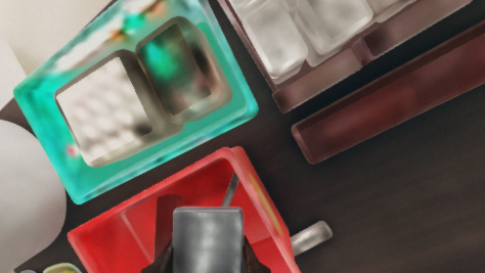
If the end effector travels 3 cm straight along where it's pointed, does it stop short of the long dark red block near (325, 129)? Answer in JSON.
Answer:
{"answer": false}
The gripper must shift which way to line up with the long dark red block near (325, 129), left or right? Answer in JSON.
Answer:
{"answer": "right"}
Which way in the onboard image, up or down, gets the tool pointing at the long dark red block near (325, 129)? Answer in JSON.
Answer:
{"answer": "up"}
